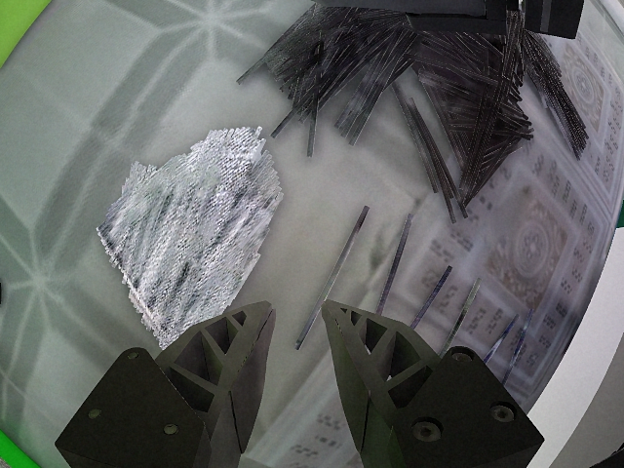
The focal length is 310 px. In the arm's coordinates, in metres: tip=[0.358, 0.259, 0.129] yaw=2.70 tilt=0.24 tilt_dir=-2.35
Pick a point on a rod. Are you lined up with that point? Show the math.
Rod: pixel (332, 275)
Where the gripper would land: (287, 274)
Offset right in the image ≈ 0.031 m
Offset up in the image ≈ -0.001 m
Image right, in the arm's axes = (cos(yaw), sin(yaw)) = (cos(2.70), sin(2.70)) = (-0.904, 0.427)
Image up, in the arm's axes = (-sin(yaw), cos(yaw)) = (-0.427, -0.904)
Move = offset right · image right + offset up · image up = 0.031 · (-0.904, 0.427) + (-0.001) · (-0.427, -0.904) = (-0.028, 0.014) m
Goal = tip + move = (0.358, 0.259) + (-0.028, 0.014) = (0.330, 0.273) m
Length of the move = √((-0.028)² + 0.014²) = 0.031 m
Lined up (within 0.02 m)? 0.031 ≥ 0.02, so no
